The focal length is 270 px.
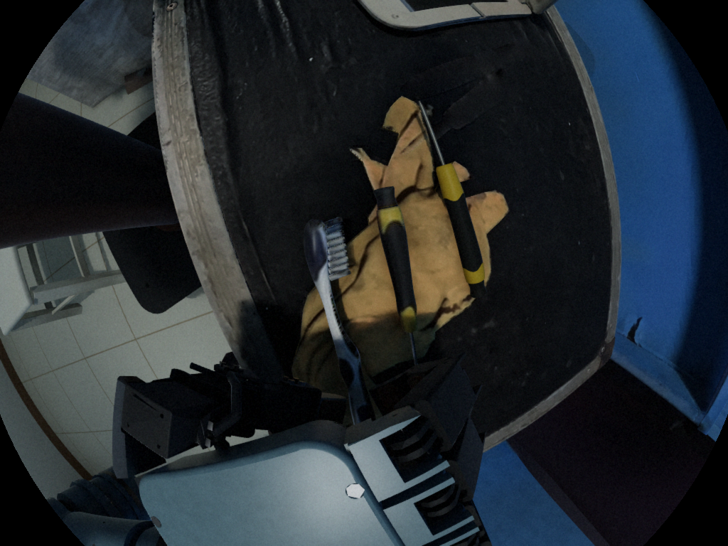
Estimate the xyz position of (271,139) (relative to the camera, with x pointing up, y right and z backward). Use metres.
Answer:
(0.089, -0.062, -0.157)

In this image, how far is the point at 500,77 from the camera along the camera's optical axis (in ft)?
0.58

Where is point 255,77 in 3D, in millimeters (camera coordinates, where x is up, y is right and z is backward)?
(138, -76, -144)

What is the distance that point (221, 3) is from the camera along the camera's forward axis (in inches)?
4.63

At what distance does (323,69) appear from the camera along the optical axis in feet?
0.50

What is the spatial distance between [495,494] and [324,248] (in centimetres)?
107.5

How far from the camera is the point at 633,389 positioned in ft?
0.91

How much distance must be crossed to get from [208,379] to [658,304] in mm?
576

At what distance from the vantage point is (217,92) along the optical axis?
140 millimetres

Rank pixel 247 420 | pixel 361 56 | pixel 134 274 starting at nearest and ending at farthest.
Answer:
pixel 247 420
pixel 361 56
pixel 134 274

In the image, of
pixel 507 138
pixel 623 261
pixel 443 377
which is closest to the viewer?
pixel 443 377

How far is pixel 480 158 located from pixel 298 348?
0.664ft

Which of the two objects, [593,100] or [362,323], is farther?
[593,100]

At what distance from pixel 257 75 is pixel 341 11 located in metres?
0.09

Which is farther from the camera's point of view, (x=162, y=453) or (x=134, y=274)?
(x=134, y=274)

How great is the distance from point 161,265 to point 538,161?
75.4 cm

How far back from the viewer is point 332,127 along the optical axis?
0.538 ft

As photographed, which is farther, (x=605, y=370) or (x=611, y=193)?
(x=605, y=370)

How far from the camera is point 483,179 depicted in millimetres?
194

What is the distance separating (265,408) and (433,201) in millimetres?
162

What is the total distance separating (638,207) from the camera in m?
0.26

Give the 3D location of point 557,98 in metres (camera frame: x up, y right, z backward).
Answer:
(0.189, 0.210, -0.194)

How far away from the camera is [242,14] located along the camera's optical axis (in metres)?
0.13
